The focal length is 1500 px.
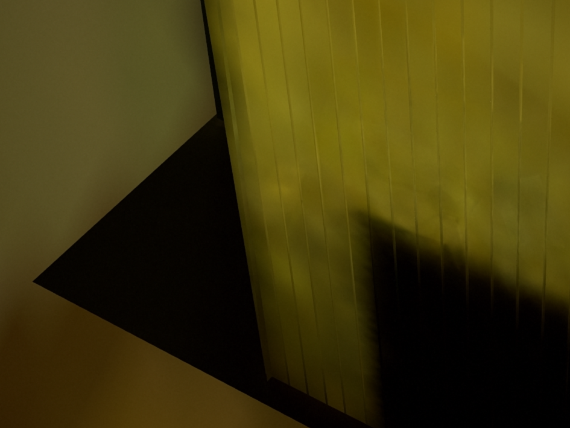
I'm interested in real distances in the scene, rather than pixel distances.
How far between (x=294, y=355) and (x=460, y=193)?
131.0 centimetres

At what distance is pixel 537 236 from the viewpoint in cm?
405.6

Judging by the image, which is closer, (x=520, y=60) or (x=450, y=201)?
(x=520, y=60)

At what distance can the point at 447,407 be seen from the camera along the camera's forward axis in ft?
15.928

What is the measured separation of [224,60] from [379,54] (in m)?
0.612

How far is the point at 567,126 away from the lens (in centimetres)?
372.5

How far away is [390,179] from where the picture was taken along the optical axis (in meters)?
4.291

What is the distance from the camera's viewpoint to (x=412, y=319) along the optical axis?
4664mm

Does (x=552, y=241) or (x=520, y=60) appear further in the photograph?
(x=552, y=241)

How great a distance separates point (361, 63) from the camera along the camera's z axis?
159.51 inches

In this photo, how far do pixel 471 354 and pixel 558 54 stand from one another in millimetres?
1287

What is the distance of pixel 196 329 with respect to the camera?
5.637m

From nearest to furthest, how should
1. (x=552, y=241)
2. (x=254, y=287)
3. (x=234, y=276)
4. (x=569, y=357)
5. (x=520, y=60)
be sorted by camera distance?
1. (x=520, y=60)
2. (x=552, y=241)
3. (x=569, y=357)
4. (x=254, y=287)
5. (x=234, y=276)

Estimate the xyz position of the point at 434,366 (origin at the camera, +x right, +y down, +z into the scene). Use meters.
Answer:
(0.473, 0.481, 4.752)

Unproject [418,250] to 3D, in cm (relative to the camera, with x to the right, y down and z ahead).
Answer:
(39.2, 10.8, 442.3)

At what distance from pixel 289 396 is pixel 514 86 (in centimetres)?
196.2

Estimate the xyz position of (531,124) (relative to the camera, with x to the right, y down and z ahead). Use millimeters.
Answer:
(622, -226, 3801)

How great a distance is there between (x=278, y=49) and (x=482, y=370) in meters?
1.190

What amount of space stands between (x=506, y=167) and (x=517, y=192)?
0.266 ft

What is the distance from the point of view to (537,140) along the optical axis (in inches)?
150.48

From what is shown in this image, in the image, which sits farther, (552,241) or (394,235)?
(394,235)

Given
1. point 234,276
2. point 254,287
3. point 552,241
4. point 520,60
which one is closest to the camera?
point 520,60

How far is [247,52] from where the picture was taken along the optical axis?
4331 millimetres
